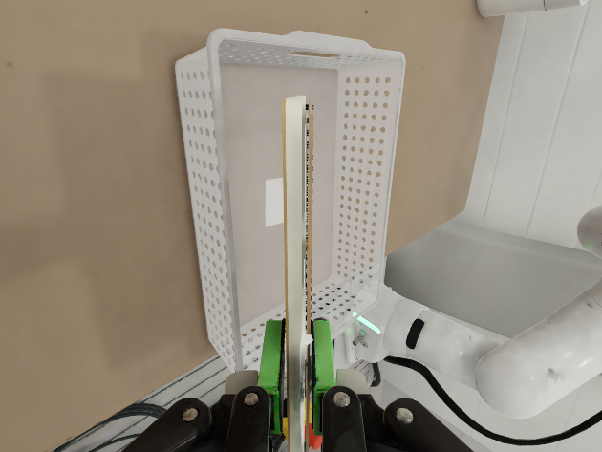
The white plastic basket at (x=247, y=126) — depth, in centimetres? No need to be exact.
31 centimetres
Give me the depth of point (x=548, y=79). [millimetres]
1457 millimetres
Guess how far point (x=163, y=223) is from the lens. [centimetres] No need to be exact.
28 centimetres
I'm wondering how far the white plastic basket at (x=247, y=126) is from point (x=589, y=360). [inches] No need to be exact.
25 inches
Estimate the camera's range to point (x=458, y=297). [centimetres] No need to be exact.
187 centimetres
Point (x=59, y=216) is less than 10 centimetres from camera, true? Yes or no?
no
